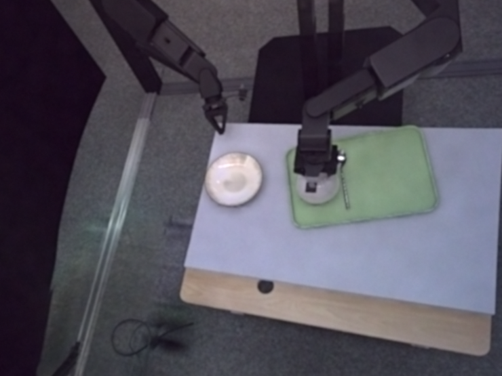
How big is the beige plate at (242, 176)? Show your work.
Actual span ~ 17.9 cm
Edge pixels: (205, 179), (262, 179)
Span in pixels = 262 - 205 = 57 px
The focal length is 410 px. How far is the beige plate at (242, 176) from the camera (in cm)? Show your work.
Depth = focal length * actual span / span in pixels = 410 * 17.9 / 57 = 128.8 cm
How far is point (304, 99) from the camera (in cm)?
173.5
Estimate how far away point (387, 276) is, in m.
1.07
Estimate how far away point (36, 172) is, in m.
2.08
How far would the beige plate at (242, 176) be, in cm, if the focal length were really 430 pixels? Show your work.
Depth = focal length * actual span / span in pixels = 430 * 17.9 / 57 = 135.0 cm
